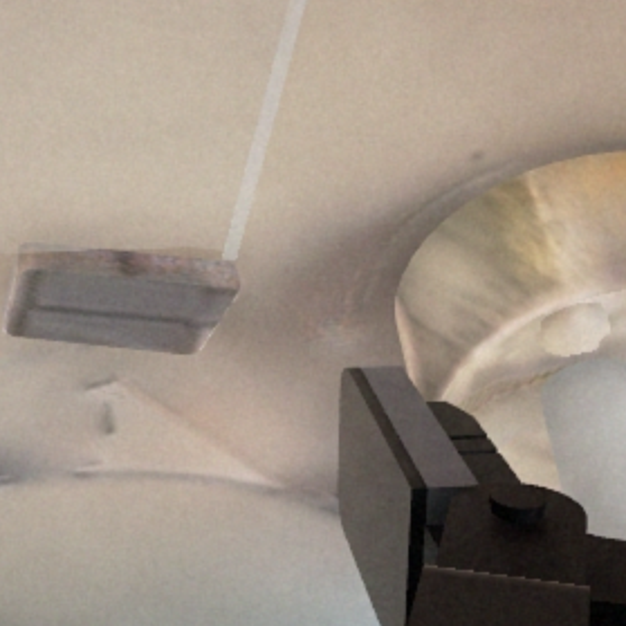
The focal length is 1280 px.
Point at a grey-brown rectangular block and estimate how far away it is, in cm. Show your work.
Position in the image: (39, 288)
Edge pixels: (6, 288), (226, 310)
Size in the image = sqrt((226 - 6)**2 + (310 - 288)**2) = 221 px
Real size ~ 3.3 cm
Distance from the camera = focal length * real size / size in the image = 1280 * 3.3 / 221 = 19.1 cm
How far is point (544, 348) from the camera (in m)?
0.170
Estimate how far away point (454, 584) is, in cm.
9.4
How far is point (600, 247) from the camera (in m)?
0.164
